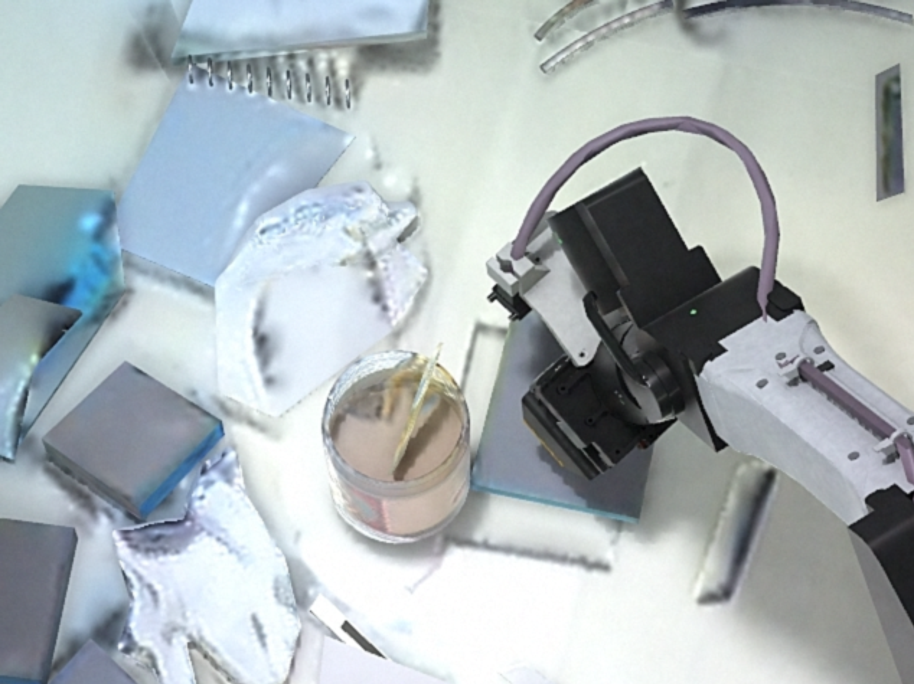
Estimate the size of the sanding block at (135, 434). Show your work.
Actual size ~ 7.2 cm
Opposite edges: (89, 483), (176, 391)
Size in the image = sqrt((176 - 89)**2 + (483 - 391)**2) = 127 px
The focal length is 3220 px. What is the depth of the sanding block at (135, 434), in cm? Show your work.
Distance from the camera = focal length * actual size / size in the image = 3220 * 7.2 / 127 = 182.6 cm
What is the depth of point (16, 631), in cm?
178.8
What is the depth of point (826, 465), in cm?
145.9
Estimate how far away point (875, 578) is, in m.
1.395
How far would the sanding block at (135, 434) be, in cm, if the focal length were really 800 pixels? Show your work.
Distance from the camera = focal length * actual size / size in the image = 800 * 7.2 / 127 = 45.4 cm
